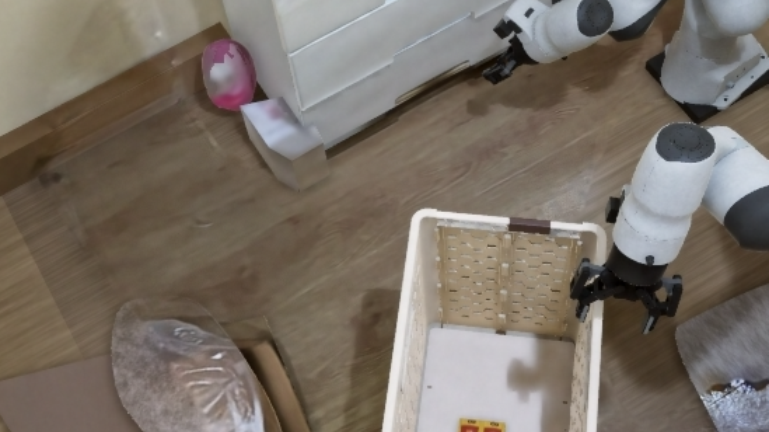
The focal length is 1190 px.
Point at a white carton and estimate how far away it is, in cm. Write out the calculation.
Pixel: (276, 145)
Opposite edges: (263, 101), (313, 184)
Apparent size = sqrt((313 - 263)^2 + (184 - 101)^2) = 97 px
Real size ≈ 19.9 cm
Depth = focal length * real size / apparent size = 1190 * 19.9 / 97 = 244.1 cm
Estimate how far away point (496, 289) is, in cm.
204.3
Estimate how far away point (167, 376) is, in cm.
225.9
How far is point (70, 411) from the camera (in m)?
2.271
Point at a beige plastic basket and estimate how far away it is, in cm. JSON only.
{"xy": [423, 408], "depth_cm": 213.4}
